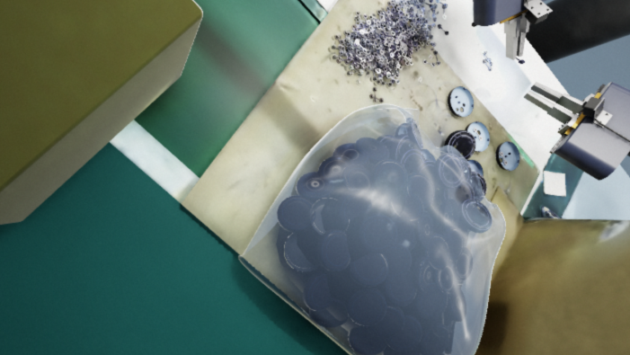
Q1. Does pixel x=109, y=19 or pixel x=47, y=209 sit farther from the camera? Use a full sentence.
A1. Ranking pixel x=109, y=19 and pixel x=47, y=209 by depth, the farther comes out as pixel x=47, y=209.

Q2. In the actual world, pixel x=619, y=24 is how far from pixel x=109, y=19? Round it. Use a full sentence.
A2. Pixel x=619, y=24 and pixel x=109, y=19 are 44 in apart.

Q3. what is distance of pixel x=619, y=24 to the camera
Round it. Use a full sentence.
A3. Pixel x=619, y=24 sits 38 in from the camera.

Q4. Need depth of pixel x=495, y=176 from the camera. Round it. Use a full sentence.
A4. Looking through the camera, pixel x=495, y=176 is about 34 in away.

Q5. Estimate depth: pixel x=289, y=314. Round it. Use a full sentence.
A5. Seen from the camera, pixel x=289, y=314 lies at a depth of 25 in.

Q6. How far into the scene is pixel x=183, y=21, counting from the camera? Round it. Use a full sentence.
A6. The scene depth at pixel x=183, y=21 is 14 in.

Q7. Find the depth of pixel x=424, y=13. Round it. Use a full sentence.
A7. In camera coordinates, pixel x=424, y=13 has a depth of 32 in.

